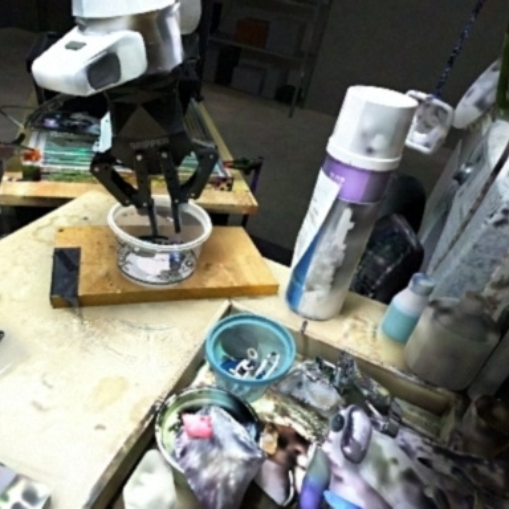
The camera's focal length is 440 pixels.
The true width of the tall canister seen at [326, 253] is 7 centimeters.
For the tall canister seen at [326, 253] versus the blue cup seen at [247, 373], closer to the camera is the blue cup.
